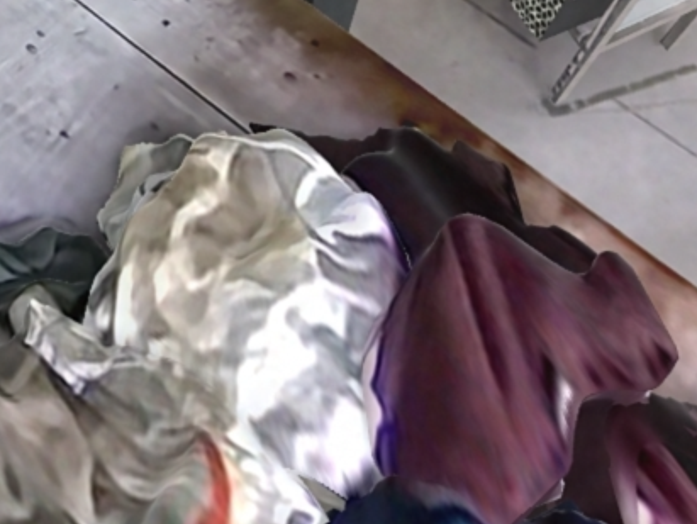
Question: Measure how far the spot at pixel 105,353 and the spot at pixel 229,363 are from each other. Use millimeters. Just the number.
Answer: 68

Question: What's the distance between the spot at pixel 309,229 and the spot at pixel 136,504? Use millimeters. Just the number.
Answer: 151

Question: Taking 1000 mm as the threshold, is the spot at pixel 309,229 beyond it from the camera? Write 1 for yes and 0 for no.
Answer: 0

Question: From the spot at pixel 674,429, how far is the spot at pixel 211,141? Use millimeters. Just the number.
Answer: 268

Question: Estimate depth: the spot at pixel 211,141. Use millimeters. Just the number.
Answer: 471

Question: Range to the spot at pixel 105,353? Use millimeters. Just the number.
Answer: 434

